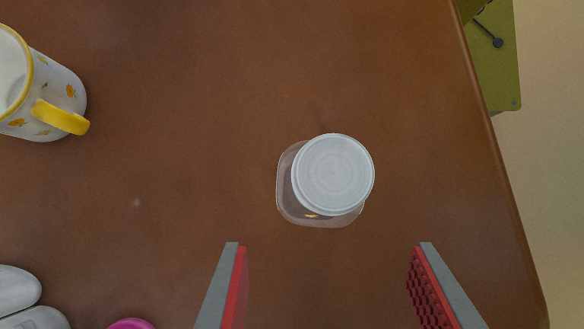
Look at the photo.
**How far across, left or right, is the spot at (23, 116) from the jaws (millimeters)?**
left by 261 mm

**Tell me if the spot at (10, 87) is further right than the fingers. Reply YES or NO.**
NO

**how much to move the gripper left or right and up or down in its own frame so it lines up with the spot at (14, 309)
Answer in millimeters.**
left by 289 mm and down by 182 mm

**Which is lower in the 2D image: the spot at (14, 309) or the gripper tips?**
the spot at (14, 309)

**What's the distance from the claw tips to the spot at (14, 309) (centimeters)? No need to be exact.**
about 36 cm

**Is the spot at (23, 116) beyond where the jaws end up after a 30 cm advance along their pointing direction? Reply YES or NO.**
NO

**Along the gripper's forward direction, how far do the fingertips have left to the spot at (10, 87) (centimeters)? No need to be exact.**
about 26 cm

